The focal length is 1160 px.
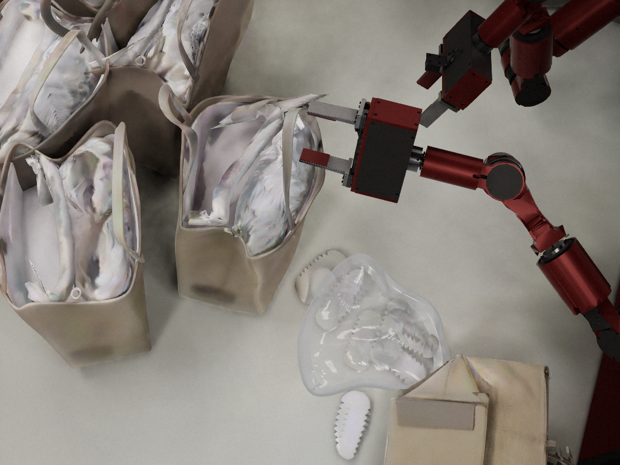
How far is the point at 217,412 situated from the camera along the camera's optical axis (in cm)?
197.6

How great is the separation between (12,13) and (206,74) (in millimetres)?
336

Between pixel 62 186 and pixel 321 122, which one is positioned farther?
pixel 321 122

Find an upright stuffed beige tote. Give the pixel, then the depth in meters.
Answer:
(241,150), 1.928 meters

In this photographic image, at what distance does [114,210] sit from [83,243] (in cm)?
13.3

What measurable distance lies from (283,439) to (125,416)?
0.269m

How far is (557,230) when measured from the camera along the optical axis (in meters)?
1.728

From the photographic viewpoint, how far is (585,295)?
5.640ft

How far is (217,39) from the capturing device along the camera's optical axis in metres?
1.955

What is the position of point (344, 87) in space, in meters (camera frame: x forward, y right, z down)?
(2.232, 0.066, -0.278)

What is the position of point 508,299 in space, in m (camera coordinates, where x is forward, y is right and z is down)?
(2.087, 0.355, 0.120)

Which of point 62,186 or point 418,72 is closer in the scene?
point 62,186

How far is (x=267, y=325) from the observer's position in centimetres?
204.1

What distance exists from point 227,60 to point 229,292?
453mm

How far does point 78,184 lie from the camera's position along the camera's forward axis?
1.792 metres

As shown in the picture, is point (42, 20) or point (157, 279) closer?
point (42, 20)

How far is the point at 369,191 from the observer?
1.744m

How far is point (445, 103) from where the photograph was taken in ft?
6.217
